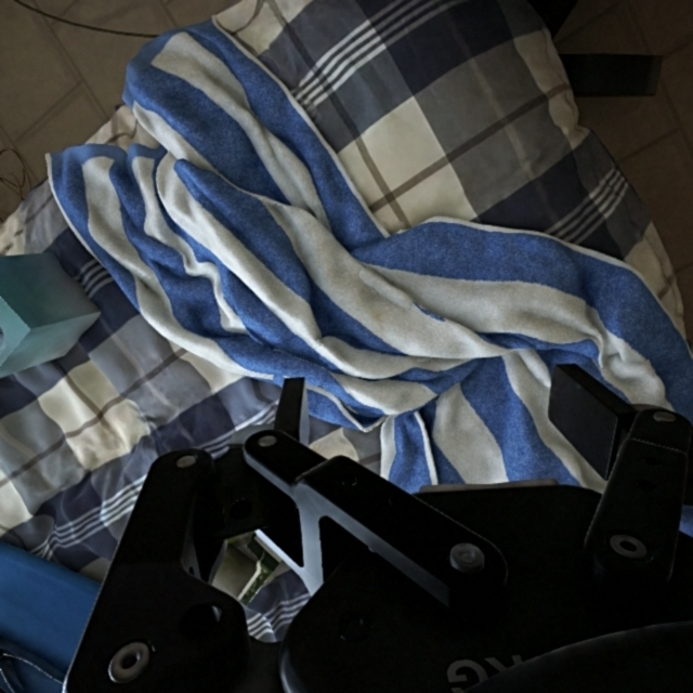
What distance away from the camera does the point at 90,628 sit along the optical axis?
0.224ft

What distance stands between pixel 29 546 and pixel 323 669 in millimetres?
1008

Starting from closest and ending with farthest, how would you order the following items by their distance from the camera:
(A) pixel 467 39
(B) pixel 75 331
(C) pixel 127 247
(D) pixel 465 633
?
(D) pixel 465 633
(A) pixel 467 39
(C) pixel 127 247
(B) pixel 75 331

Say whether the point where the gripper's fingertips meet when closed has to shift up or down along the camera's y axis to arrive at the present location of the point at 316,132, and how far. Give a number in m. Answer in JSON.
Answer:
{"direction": "up", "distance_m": 0.265}

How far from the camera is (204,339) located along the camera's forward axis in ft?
1.928

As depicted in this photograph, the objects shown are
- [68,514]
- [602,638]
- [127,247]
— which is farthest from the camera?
[68,514]

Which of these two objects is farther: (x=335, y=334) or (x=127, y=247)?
(x=127, y=247)

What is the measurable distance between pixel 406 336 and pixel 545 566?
46.6cm

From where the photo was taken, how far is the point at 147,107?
0.554 m

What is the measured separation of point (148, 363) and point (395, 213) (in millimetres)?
410

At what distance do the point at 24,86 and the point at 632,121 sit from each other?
63.20 inches

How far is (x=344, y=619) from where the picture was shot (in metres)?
0.070

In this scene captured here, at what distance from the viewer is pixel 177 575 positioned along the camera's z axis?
0.077m

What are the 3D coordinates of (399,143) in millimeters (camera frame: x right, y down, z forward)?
(61, -237, 544)

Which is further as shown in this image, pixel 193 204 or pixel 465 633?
pixel 193 204

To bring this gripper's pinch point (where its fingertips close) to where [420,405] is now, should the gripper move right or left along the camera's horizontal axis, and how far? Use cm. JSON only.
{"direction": "right", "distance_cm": 6.2}

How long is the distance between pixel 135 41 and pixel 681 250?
1.492 meters

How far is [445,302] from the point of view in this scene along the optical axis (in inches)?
21.73

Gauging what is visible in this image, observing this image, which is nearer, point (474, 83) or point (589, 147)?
point (474, 83)

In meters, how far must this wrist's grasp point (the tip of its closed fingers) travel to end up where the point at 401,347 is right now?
0.375

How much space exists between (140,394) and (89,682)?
721 millimetres

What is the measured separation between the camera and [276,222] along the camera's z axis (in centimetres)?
57.1

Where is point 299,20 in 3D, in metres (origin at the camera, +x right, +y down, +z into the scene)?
(-0.055, -0.379, 0.540)

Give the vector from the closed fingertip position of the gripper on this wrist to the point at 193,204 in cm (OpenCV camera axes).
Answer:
(-20.3, -17.5, 35.8)

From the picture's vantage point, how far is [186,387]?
2.209 ft

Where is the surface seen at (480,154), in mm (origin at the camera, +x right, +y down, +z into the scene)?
(158, -227, 549)

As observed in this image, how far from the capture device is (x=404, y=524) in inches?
3.13
